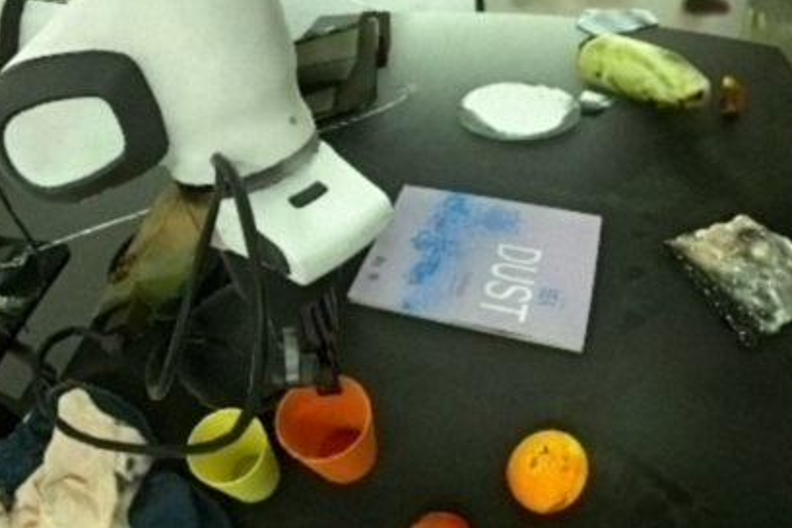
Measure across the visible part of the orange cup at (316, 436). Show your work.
Actual size ~ 7.2 cm
Edges: (283, 446), (372, 420)
Size in pixels = sqrt((372 - 283)**2 + (446 - 420)**2) = 93 px
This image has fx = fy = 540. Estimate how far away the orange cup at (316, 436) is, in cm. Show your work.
Distance from the camera = focal length * actual size / size in pixels = 540 * 7.2 / 93 = 41.8 cm
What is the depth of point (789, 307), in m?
0.503
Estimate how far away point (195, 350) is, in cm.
59.6
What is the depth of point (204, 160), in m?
0.261
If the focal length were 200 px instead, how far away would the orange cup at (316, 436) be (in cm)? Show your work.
Distance from the camera = focal length * actual size / size in pixels = 200 * 7.2 / 93 = 15.5 cm
